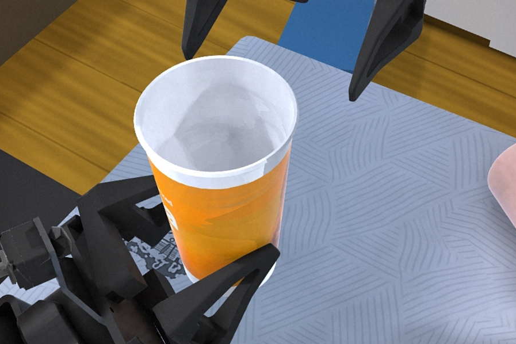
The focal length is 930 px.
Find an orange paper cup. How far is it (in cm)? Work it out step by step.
Pixel: (231, 122)
Edges: (156, 184), (293, 134)
Size in the image = √((293 - 156)² + (184 - 134)²) = 146 px
Physical size ≈ 8.0 cm
Distance = focal length · physical size / size in the image = 930 · 8.0 / 146 = 51.0 cm
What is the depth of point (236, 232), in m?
0.513
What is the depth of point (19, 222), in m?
1.317
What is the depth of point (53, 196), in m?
1.345
